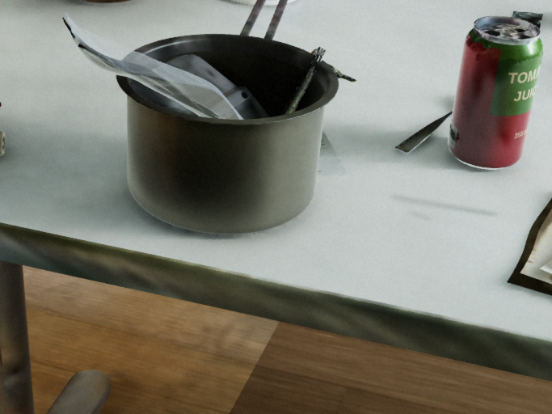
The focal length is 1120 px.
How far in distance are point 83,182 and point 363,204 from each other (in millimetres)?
232

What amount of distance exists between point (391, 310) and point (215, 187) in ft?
0.52

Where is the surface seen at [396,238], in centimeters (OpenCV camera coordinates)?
(9.4, 2.4, 88.8)

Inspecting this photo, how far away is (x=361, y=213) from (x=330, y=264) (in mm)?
84

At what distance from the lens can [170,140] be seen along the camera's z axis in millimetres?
832

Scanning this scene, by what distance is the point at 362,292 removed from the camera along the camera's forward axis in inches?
32.23

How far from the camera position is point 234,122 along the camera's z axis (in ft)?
2.65

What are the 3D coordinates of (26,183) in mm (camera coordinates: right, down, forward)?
(-207, -20, 919)

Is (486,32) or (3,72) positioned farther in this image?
(3,72)

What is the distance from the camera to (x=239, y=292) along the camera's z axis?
833 millimetres

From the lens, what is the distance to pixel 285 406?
1.83m

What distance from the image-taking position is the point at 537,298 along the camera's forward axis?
32.64 inches

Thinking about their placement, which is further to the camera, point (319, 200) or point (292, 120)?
point (319, 200)

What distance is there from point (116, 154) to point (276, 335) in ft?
3.50

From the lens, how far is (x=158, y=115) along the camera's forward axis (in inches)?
32.65

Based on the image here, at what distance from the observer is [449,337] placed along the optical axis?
80.5 centimetres

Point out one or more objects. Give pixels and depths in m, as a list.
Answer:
- metal pot (272,153): 0.838 m
- plastic packet (200,90): 0.838 m
- red can (483,144): 0.980 m

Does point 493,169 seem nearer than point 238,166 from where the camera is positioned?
No
